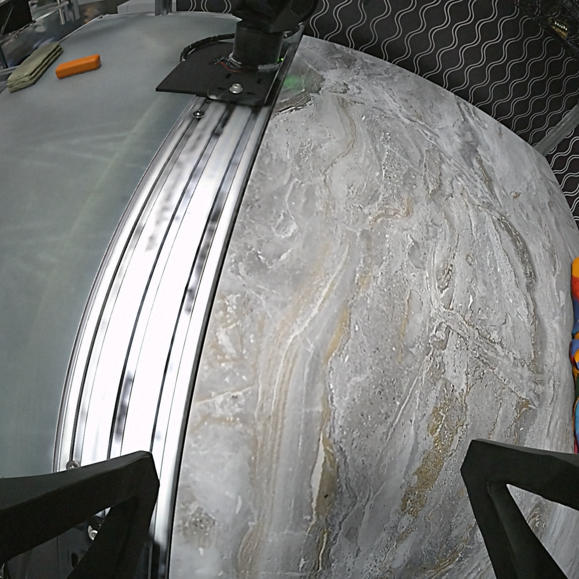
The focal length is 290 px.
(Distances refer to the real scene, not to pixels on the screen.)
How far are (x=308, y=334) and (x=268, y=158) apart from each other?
17.3 cm

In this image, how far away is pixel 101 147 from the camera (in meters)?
0.228

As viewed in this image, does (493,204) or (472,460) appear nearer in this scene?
(472,460)

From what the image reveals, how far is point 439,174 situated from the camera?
32.0 cm

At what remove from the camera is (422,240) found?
0.268m

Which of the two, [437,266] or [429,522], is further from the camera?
[437,266]

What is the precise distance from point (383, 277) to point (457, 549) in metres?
0.277

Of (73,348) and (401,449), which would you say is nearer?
(73,348)

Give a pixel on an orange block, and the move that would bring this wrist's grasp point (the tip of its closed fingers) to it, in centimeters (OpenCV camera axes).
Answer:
(64, 70), offset (-34.5, -38.1, 18.4)

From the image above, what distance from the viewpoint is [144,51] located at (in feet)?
1.018

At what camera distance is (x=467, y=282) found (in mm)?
264

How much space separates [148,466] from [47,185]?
0.934ft

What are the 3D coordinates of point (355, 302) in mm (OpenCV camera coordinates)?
(53, 11, 227)

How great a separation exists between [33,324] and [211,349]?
5.77 inches

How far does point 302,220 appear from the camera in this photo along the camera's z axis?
0.245 meters

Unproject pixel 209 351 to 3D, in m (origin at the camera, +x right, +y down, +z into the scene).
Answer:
(-0.055, 0.042, 0.191)

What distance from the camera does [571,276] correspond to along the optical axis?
341 mm

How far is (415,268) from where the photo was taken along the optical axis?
253 millimetres
